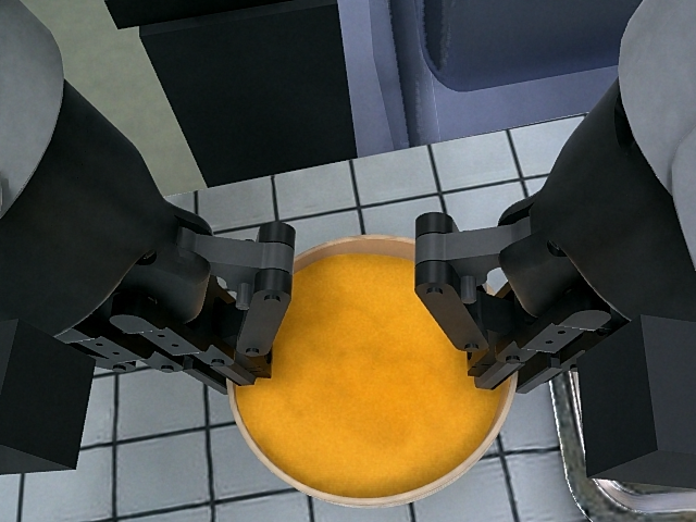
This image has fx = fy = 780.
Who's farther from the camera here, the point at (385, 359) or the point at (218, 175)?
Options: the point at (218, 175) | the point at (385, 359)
the point at (218, 175)
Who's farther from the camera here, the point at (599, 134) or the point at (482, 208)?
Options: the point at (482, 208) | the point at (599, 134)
the point at (482, 208)
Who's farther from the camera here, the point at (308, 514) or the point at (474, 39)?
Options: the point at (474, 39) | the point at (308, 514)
the point at (474, 39)
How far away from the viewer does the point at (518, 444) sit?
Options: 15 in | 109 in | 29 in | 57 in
15 in
